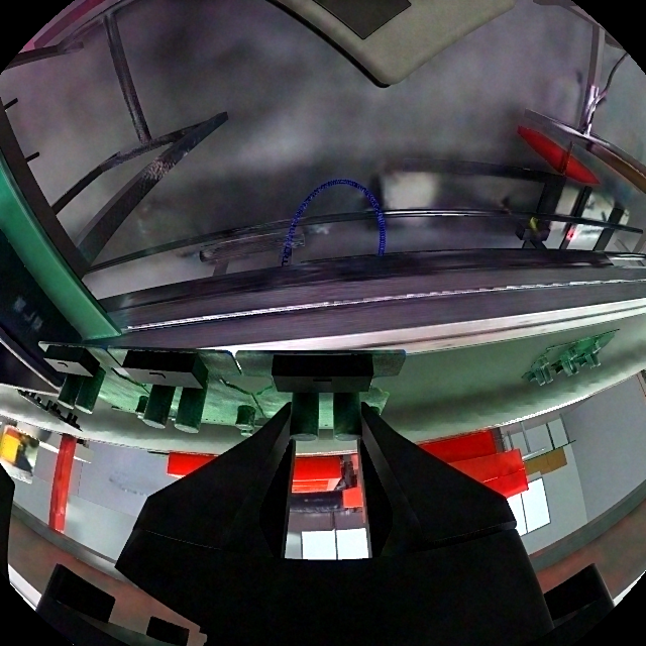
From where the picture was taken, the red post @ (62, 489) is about 51.5 cm away.
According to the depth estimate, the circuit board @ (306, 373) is 8.7 cm from the camera.
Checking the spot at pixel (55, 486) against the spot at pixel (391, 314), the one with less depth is the spot at pixel (391, 314).
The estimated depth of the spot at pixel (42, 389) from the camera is 19.2 cm.
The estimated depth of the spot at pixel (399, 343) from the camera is 24.2 cm.
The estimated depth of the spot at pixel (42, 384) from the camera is 19.6 cm.
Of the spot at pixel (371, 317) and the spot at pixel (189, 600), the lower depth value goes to the spot at pixel (189, 600).
